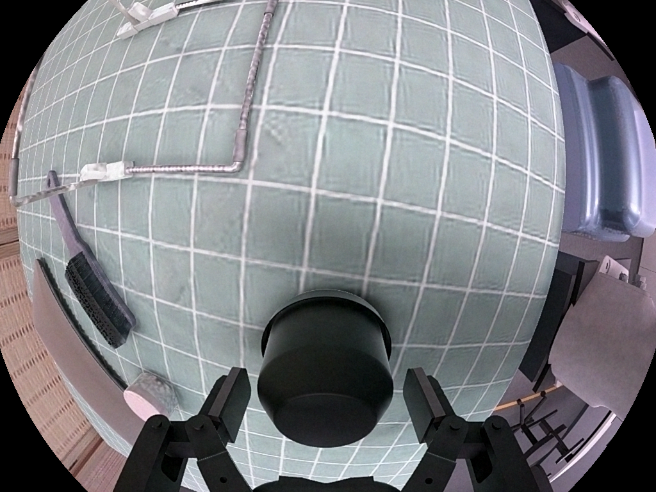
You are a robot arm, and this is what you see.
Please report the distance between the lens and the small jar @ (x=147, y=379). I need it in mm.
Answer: Roughly 157 millimeters from the viewpoint.
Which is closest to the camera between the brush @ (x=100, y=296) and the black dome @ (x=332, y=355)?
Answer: Closer: the black dome
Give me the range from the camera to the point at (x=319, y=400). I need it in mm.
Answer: Close to 81 millimeters.
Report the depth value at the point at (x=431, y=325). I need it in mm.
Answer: Approximately 152 millimeters.
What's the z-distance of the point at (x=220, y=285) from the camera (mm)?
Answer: Roughly 145 millimeters.
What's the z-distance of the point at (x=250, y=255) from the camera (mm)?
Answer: Around 141 millimeters.
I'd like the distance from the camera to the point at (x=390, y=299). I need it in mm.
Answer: It's 147 millimeters away.
